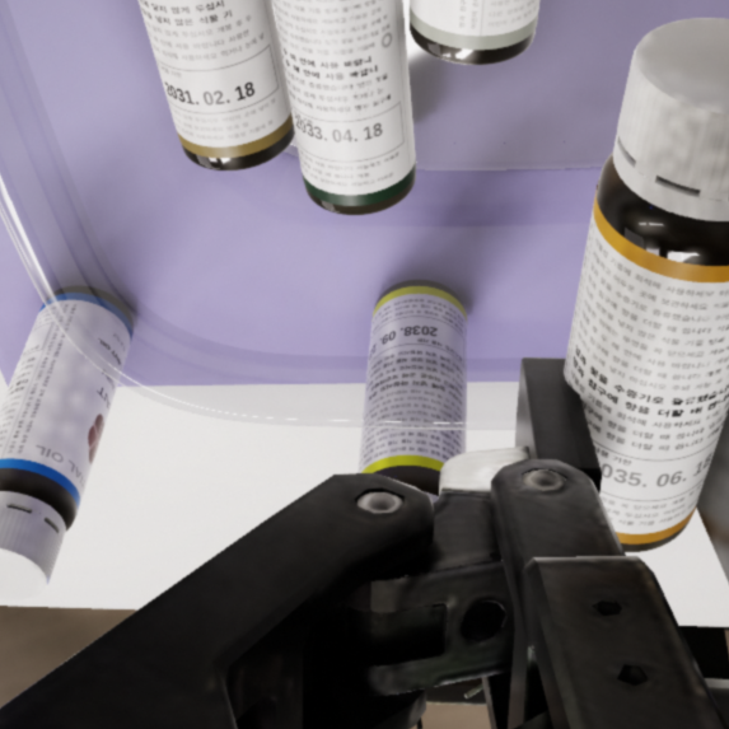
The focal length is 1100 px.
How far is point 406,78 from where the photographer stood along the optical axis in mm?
210

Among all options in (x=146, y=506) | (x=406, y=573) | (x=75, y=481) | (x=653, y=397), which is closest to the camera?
(x=406, y=573)

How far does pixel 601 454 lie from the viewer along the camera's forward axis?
15.3 centimetres

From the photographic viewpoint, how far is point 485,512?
0.127 m

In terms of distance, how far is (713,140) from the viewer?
114mm

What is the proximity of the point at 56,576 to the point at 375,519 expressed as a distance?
0.972ft

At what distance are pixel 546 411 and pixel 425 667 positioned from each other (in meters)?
0.040

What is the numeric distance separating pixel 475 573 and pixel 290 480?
0.222m

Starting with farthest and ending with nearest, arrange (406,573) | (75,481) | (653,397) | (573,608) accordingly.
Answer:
(75,481) > (653,397) > (406,573) > (573,608)

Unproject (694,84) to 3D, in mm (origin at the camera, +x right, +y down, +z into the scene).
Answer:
(35, -30, 115)

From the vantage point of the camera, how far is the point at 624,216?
12.7cm

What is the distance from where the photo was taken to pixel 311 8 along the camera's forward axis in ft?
0.627

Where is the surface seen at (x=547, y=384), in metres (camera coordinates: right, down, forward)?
(0.026, 0.003, 0.153)

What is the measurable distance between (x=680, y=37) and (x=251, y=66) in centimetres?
10.1

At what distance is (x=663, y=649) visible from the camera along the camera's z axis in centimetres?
8.8

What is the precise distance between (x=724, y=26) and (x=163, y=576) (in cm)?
30.1

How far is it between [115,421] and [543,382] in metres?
0.195

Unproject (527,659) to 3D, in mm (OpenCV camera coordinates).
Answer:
(15, 27, 99)

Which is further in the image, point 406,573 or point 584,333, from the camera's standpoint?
point 584,333

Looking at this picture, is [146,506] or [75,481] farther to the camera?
[146,506]

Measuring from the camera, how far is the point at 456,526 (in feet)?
0.408

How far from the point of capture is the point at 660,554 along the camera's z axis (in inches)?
13.82

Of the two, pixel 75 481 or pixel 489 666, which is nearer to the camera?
pixel 489 666
